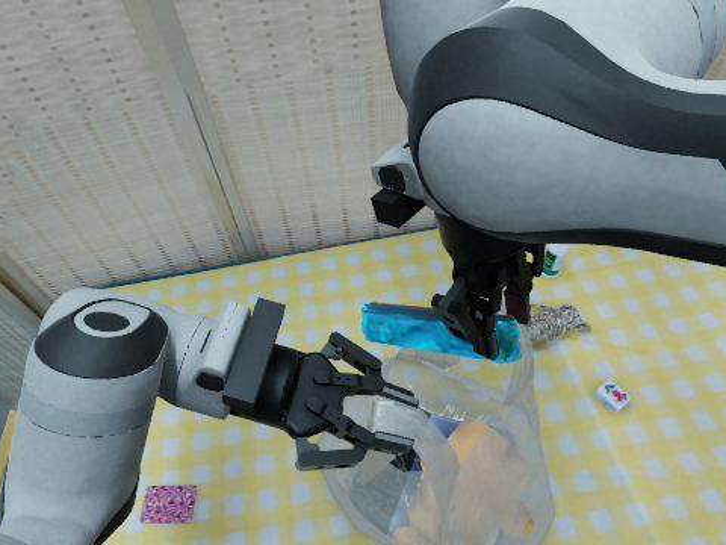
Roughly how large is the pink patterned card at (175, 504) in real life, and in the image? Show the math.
Physical size: about 8.5 cm
Opposite edges: (144, 504), (195, 504)
Size in pixels = 195 - 144 = 51 px
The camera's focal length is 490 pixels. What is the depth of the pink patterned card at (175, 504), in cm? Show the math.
Distance from the camera = focal length * physical size / size in pixels = 490 * 8.5 / 51 = 81.7 cm
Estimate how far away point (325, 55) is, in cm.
76.3
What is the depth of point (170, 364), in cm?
42.4
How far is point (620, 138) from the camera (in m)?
0.166
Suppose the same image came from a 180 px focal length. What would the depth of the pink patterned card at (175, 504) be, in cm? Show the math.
Distance from the camera = focal length * physical size / size in pixels = 180 * 8.5 / 51 = 30.0 cm
